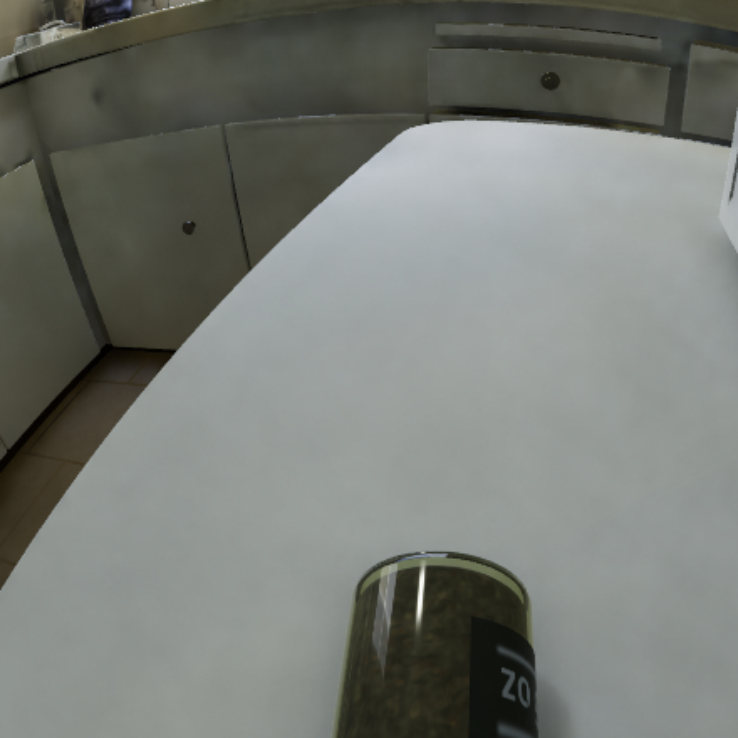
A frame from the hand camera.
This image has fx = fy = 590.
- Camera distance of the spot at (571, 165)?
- Maybe 48.1 centimetres.
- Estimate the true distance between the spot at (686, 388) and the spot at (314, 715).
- ~19.1 centimetres
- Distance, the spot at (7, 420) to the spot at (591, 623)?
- Approximately 157.7 centimetres.
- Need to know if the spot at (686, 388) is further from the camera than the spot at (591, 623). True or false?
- True.
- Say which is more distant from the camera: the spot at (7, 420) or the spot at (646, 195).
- The spot at (7, 420).
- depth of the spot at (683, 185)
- It's about 43.8 centimetres away.
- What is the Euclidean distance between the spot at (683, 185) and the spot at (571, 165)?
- roughly 10.0 centimetres
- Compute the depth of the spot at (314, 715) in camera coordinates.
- Somewhere near 13.4 centimetres.
